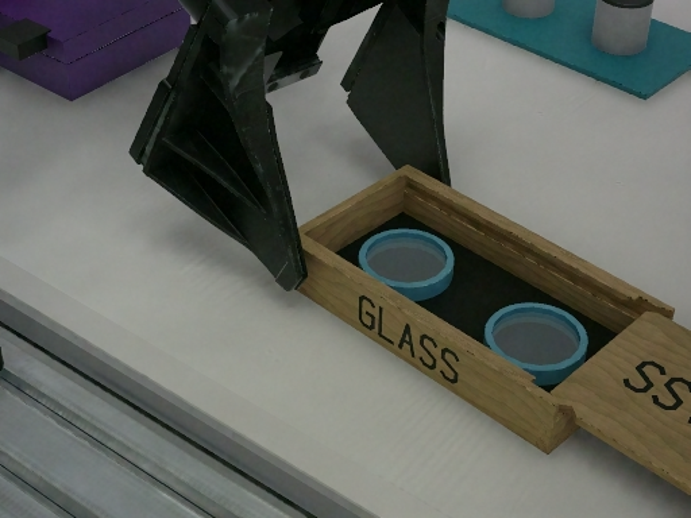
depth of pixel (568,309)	52.1 centimeters
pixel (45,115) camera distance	64.4 centimeters
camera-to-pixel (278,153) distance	49.4 centimeters
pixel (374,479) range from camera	45.4 centimeters
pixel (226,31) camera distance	45.3 centimeters
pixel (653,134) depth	63.8 centimeters
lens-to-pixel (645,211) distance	58.5 centimeters
